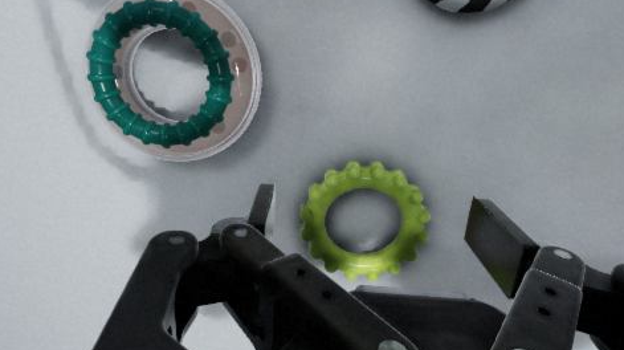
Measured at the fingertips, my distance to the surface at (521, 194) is 87 millimetres.
